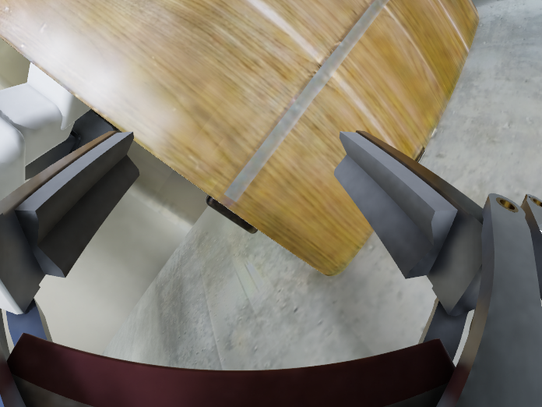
required lateral move for point (x=300, y=346) ... right
point (x=531, y=169) up/down offset (gripper frame) ... 2.3cm down
TCP to point (x=225, y=101) along tool axis ... 18.1cm
